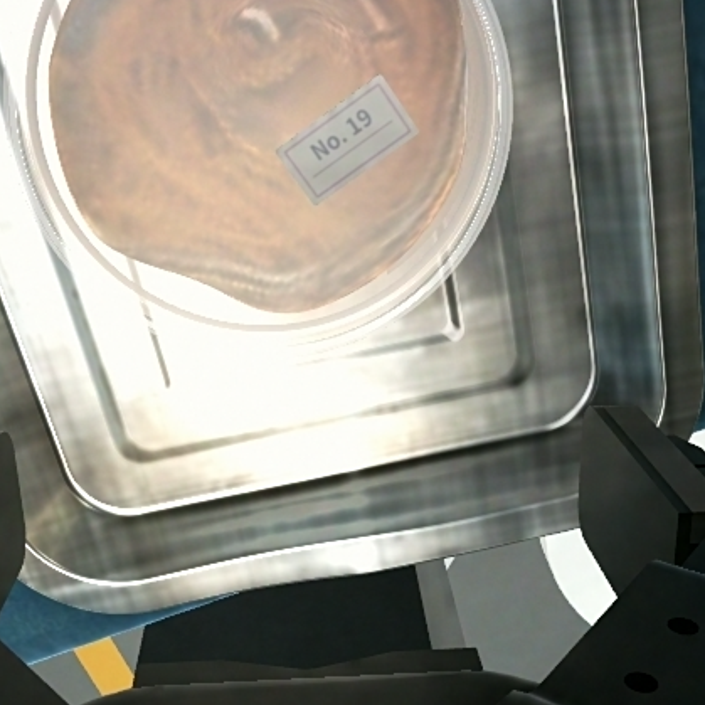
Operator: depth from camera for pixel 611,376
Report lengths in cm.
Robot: 25.2 cm.
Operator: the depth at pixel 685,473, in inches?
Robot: 4.8 in.
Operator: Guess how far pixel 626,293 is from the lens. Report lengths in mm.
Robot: 239 mm.
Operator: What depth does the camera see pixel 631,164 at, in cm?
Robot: 22.2 cm.
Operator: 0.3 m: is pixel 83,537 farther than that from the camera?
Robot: No.
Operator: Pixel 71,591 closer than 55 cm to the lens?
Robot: Yes.
